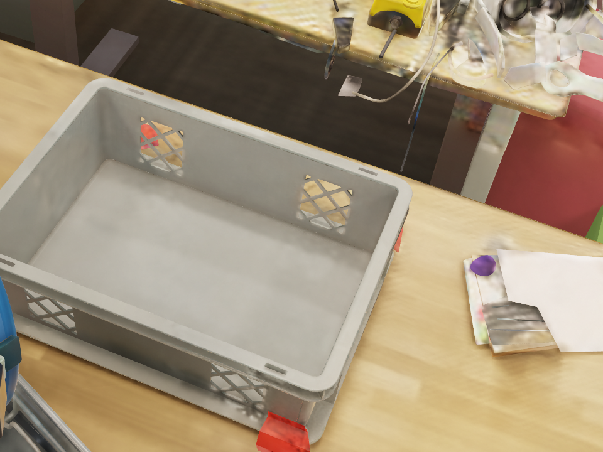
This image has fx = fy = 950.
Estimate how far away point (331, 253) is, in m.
1.118
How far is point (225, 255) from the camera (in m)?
1.103
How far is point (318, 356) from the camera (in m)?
1.023
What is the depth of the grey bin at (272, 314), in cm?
99.4
